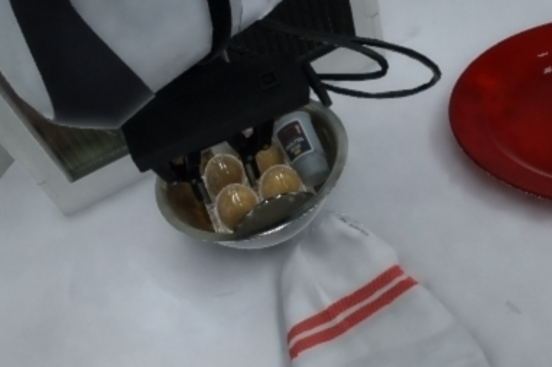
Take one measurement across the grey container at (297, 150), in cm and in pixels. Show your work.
True size ≈ 3.6 cm
Edges: (284, 156), (319, 142)
Size in the image = sqrt((319 - 284)^2 + (156 - 142)^2) = 38 px
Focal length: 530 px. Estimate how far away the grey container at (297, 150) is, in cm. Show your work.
Depth = focal length * true size / size in the image = 530 * 3.6 / 38 = 50.2 cm
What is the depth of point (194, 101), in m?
0.37
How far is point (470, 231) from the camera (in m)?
0.49
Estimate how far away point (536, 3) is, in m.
0.65
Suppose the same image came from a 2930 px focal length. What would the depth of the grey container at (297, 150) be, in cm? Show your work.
Depth = focal length * true size / size in the image = 2930 * 3.6 / 38 = 277.6 cm
